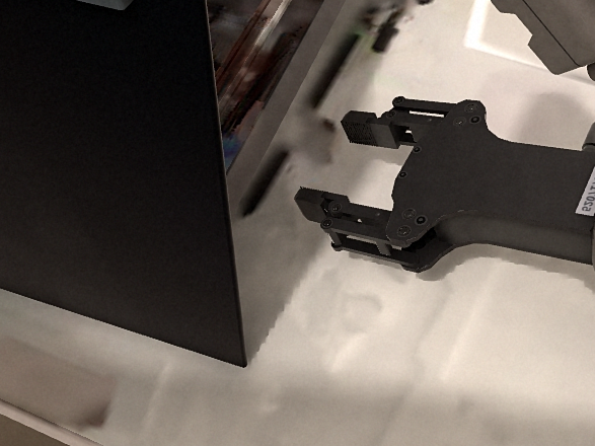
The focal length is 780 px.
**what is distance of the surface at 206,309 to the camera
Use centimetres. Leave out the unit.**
35.1

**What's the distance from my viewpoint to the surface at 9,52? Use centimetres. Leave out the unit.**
25.5

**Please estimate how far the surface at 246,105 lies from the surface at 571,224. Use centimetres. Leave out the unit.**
14.4

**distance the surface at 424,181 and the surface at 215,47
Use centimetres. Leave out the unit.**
11.4

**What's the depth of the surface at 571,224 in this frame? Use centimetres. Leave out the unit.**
31.9

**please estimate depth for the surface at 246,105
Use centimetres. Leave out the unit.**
32.9

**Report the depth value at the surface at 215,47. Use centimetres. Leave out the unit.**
35.5

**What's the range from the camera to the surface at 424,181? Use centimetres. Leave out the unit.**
36.5

